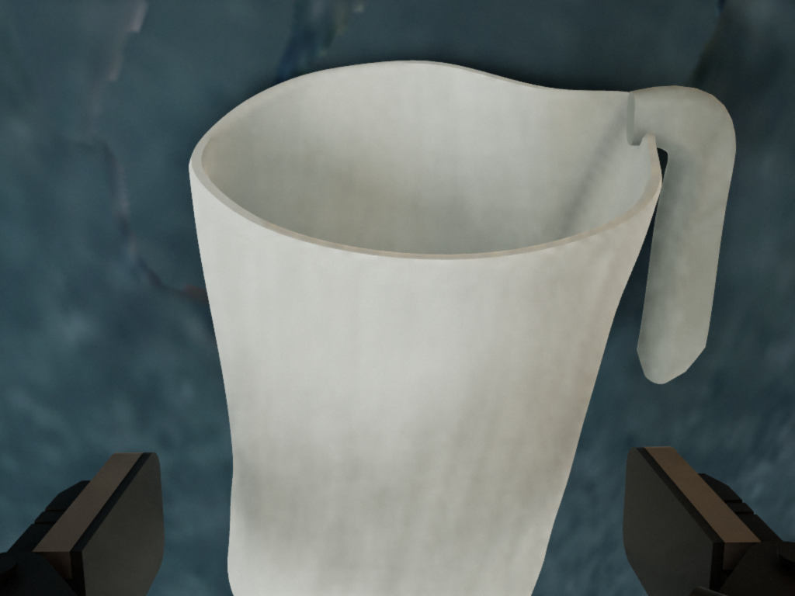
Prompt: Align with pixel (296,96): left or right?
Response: To grasp pixel (296,96), the jaws have to slide left.

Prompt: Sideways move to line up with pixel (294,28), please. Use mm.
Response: The lateral move that lines the hand up with pixel (294,28) is 20 millimeters left.

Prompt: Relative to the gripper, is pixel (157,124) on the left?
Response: yes

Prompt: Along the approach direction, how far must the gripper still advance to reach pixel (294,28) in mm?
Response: In the pointing direction, the distance still to close between the jaws and pixel (294,28) is 29 millimeters.

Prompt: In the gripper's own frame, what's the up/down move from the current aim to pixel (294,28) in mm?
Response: Viewed through the wrist-mounted camera, pixel (294,28) is displaced vertically from the gripper's boresight by 86 millimeters up.

